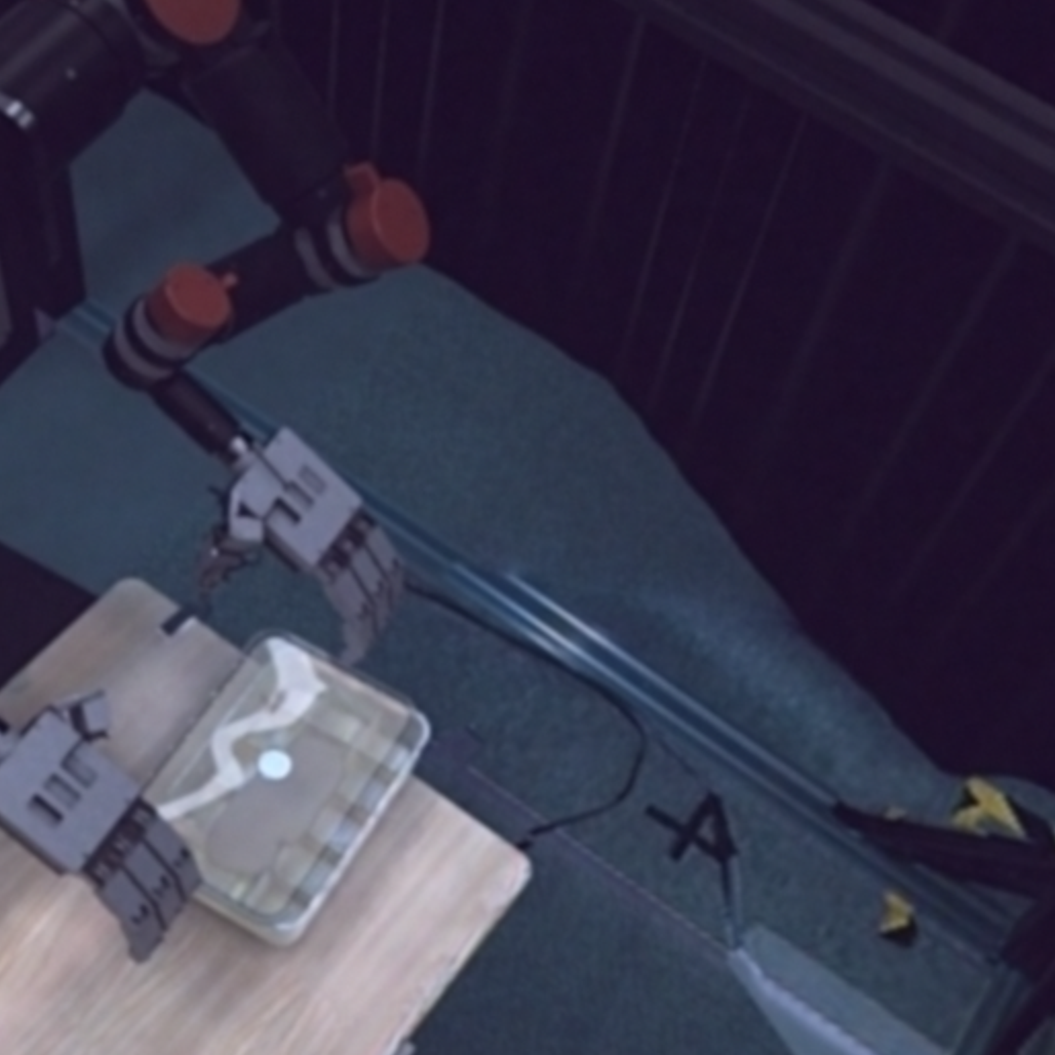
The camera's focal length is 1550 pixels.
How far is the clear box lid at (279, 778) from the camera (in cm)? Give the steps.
Physical size ≈ 21.1 cm
Edge pixels: (188, 718), (350, 826)
Size in pixels = √((350 - 188)² + (826 - 718)²) = 195 px
Depth = focal length · physical size / size in pixels = 1550 · 21.1 / 195 = 167.7 cm
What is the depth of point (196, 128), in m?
3.174
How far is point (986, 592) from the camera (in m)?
2.306
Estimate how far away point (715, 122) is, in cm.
235.9
